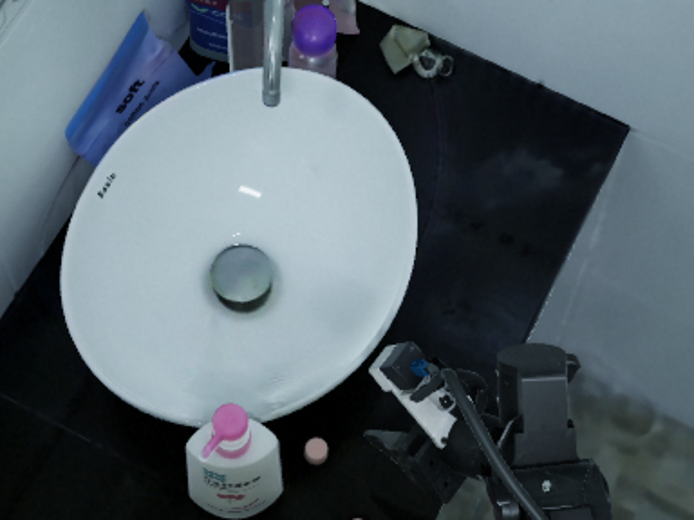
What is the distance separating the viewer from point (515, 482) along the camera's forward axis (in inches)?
47.03

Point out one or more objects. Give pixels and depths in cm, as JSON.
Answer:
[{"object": "white vessel sink", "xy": [333, 268], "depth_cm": 166.8}, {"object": "white pump bottle", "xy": [234, 486], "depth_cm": 146.9}, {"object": "sink drain stopper", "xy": [241, 268], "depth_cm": 167.5}]

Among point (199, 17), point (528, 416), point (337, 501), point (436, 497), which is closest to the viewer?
point (528, 416)

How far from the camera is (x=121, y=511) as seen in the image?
1595 mm

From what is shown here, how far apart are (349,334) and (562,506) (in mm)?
459

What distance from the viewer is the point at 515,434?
1.26 m

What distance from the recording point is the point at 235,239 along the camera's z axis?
169.3 centimetres

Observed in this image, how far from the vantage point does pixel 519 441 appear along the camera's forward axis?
1261mm

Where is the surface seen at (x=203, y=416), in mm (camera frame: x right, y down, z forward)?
(-137, 149, 1498)

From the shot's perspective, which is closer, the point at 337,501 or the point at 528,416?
the point at 528,416

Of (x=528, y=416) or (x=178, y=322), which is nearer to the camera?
(x=528, y=416)

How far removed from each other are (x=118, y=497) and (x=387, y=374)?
0.41 meters

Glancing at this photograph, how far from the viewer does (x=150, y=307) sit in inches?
64.10

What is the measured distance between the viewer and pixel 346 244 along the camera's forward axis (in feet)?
5.47

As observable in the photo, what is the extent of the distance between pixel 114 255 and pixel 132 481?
0.761 ft

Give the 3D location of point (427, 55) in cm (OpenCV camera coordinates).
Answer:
(9.2, -23.6, 180.9)

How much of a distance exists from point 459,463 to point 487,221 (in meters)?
0.46

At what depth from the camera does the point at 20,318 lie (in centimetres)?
167.1
